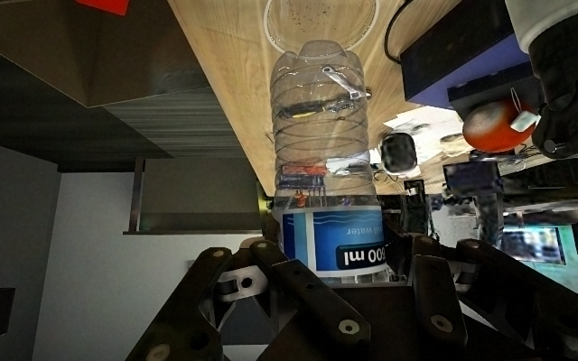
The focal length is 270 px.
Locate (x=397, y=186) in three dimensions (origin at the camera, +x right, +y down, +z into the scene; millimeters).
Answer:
(656, 35, 1616)

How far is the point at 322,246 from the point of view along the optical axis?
0.131m

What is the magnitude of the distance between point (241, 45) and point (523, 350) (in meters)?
0.439

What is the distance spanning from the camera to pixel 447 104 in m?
0.424

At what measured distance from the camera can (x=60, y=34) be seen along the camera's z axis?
0.847 metres

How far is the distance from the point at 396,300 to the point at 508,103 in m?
0.389

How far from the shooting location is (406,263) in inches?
5.16

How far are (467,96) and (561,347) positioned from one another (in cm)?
36.6

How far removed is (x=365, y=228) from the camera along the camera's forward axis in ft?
0.444

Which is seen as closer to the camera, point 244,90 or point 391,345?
point 391,345

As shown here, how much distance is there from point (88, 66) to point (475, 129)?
1186 millimetres

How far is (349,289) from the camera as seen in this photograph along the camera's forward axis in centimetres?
9.6

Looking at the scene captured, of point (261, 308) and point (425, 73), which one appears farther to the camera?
point (425, 73)

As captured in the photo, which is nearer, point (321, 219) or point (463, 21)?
point (321, 219)

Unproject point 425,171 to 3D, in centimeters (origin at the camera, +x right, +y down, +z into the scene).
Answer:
(63.0, -4.4, 123.4)

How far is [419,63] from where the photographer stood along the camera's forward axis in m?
0.391

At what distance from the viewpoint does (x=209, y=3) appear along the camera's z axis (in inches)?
13.09
